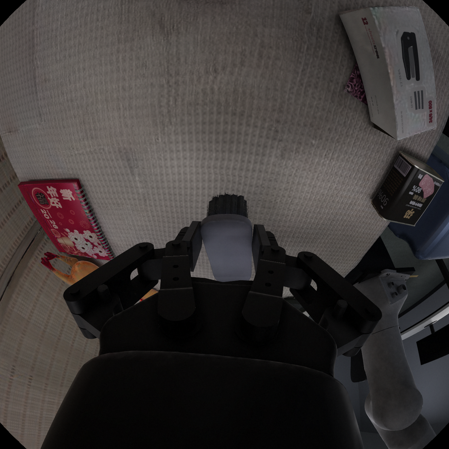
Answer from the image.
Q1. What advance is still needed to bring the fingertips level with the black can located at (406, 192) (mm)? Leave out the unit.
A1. 67

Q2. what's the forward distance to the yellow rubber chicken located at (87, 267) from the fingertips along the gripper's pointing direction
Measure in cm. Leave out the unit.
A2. 18.0

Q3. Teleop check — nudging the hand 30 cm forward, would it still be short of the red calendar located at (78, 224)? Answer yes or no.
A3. no

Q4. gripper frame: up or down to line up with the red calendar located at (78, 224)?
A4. down

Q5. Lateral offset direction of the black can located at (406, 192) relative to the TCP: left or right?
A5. right

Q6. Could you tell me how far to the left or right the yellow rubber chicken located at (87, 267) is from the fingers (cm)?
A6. left: 33.1

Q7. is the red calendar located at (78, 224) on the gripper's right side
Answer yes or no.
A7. no

